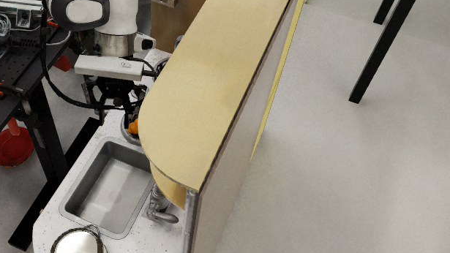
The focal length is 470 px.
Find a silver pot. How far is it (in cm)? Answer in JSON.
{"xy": [85, 250], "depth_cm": 102.4}
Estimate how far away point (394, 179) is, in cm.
186.3
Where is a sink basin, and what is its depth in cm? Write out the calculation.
Location: (108, 187)
Endpoints: (91, 224), (132, 144)
Span in the image = √((132 − 91)² + (224 − 144)²) = 90 px
Actual span ≈ 23.0 cm
Distance = focal length × actual span ÷ span in the image = 470 × 23.0 ÷ 90 = 120.1 cm
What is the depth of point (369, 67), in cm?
191.1
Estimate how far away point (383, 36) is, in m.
1.78
